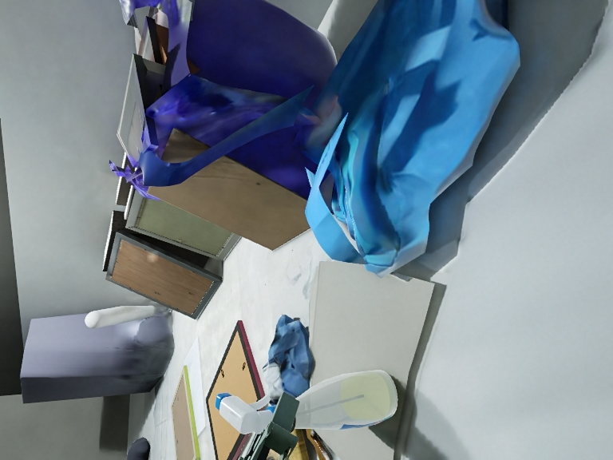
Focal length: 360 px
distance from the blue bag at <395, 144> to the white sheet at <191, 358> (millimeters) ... 1221
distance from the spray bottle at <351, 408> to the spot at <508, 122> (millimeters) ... 384
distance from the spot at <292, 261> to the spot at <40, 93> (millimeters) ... 683
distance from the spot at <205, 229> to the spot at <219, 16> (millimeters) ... 640
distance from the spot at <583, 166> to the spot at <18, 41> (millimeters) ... 975
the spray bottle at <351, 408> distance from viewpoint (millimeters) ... 447
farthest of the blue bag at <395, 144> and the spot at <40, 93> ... spot at <40, 93>
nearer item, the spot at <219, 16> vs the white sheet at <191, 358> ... spot at <219, 16>
